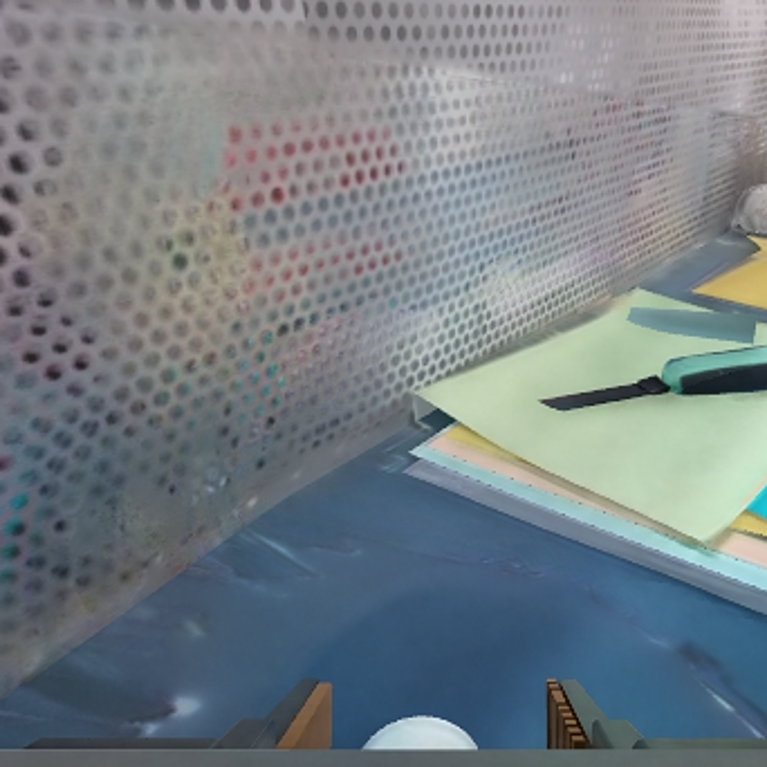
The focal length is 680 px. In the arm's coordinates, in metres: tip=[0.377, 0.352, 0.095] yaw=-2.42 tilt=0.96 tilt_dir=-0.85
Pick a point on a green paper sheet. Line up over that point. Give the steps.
Green paper sheet: at (707, 449)
Spot straight below the gripper: (439, 745)
Offset right in the image ~ 0.158 m
Offset up in the image ~ 0.248 m
Image right, in the arm's axes = (cos(yaw), sin(yaw)) = (cos(-2.42), sin(-2.42)) = (-0.751, -0.661)
Image up, in the arm's axes = (-sin(yaw), cos(yaw)) = (0.661, -0.751)
Move = offset right * image right + offset up * image up = 0.158 * (-0.751, -0.661) + 0.248 * (0.661, -0.751) = (0.045, -0.291) m
Target = tip + move = (0.377, 0.352) + (0.045, -0.291) = (0.422, 0.061) m
Distance to move = sqrt(0.045**2 + (-0.291)**2) = 0.294 m
Lined up to begin with (within 0.02 m)? 0.294 >= 0.02, so no
